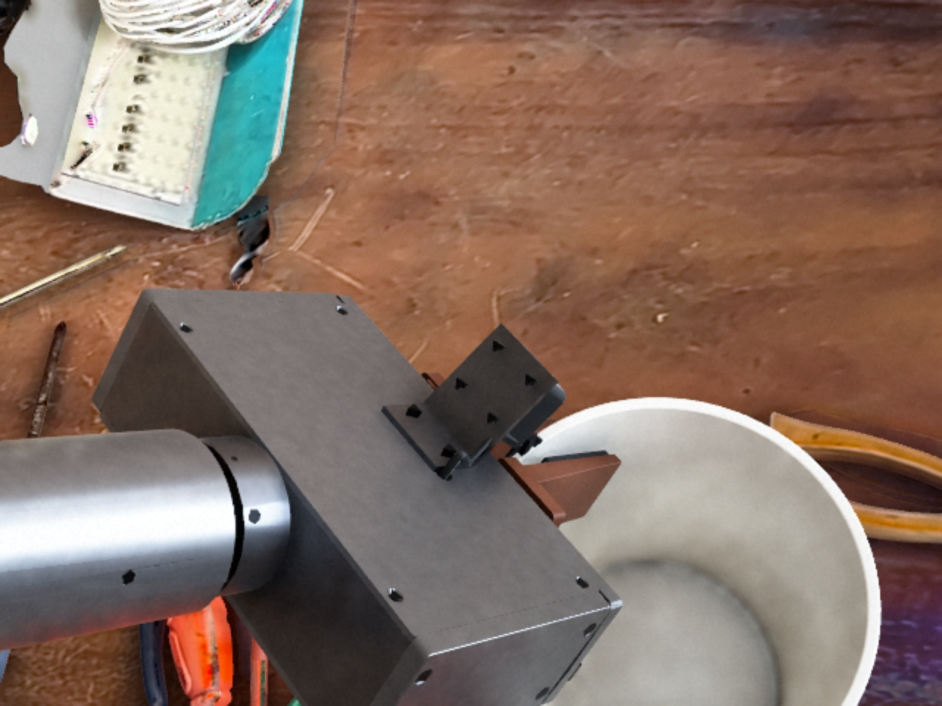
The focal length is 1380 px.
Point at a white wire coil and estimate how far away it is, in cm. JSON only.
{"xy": [142, 33], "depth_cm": 79.9}
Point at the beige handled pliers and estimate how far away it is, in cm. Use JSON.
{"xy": [839, 441], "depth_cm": 66.6}
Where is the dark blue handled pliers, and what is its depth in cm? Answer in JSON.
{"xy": [153, 680], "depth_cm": 63.6}
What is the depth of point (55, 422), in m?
0.723
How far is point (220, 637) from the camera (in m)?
0.637
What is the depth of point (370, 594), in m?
0.340
